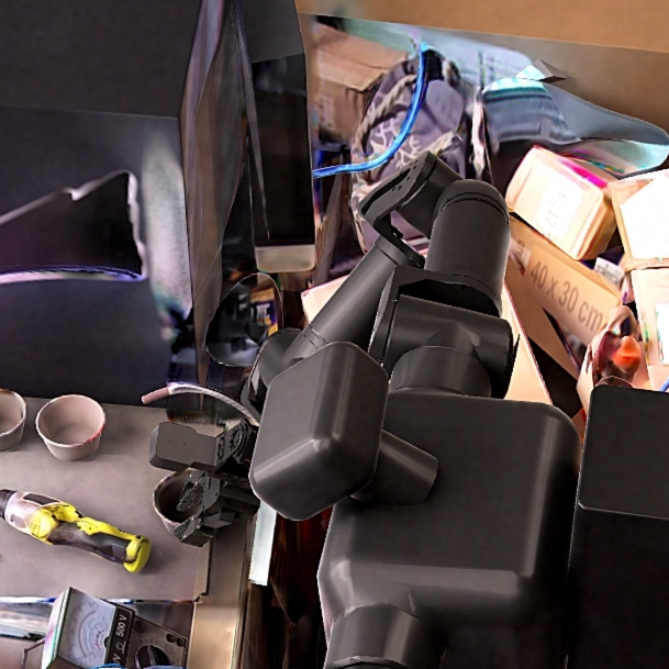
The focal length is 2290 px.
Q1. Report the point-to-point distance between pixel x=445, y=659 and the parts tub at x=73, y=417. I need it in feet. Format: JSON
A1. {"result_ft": 3.5}

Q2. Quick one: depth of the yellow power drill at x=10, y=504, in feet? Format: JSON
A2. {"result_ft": 9.4}

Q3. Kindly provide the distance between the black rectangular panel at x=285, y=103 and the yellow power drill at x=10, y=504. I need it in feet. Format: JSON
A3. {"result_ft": 2.0}

